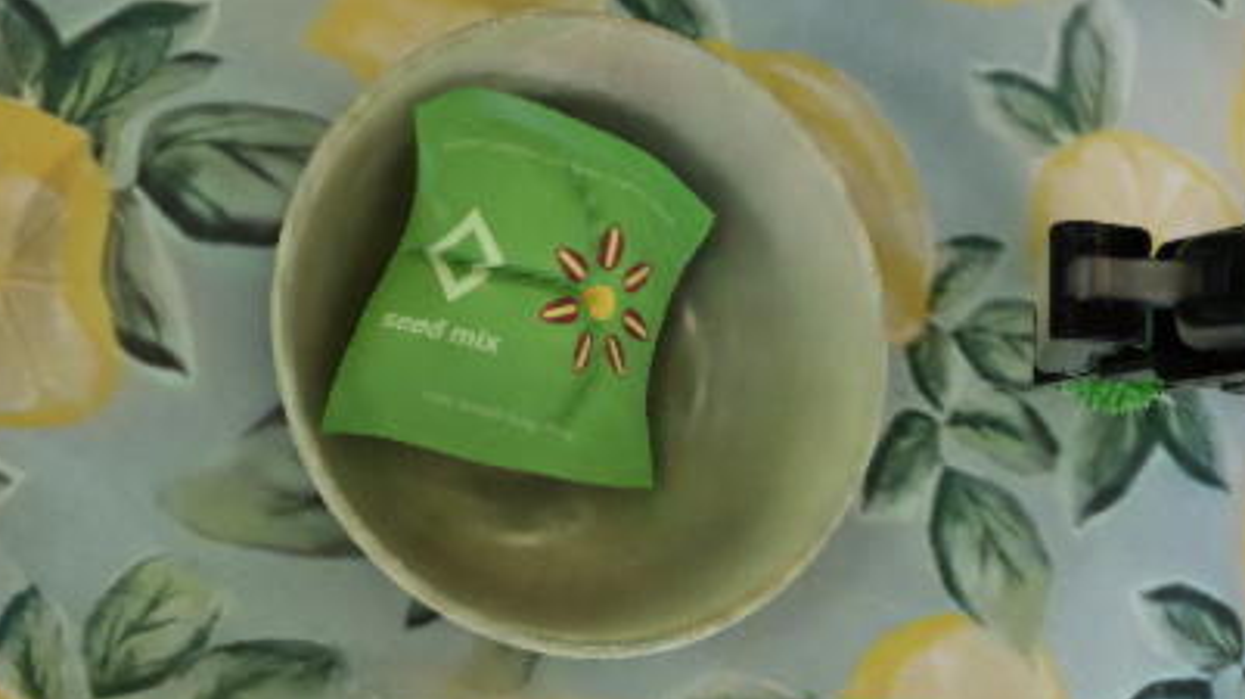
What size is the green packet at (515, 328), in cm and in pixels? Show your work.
True size: about 8.4 cm
Opposite edges: (484, 462), (566, 115)
Size in pixels = sqrt((566 - 484)^2 + (462 - 115)^2) = 357 px
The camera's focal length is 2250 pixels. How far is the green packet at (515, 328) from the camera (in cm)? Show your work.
Distance from the camera = focal length * true size / size in pixels = 2250 * 8.4 / 357 = 52.9 cm
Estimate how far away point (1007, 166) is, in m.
0.63
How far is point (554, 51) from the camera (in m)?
0.53
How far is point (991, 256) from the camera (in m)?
0.63
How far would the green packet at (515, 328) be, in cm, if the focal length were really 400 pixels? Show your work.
Distance from the camera = focal length * true size / size in pixels = 400 * 8.4 / 357 = 9.4 cm
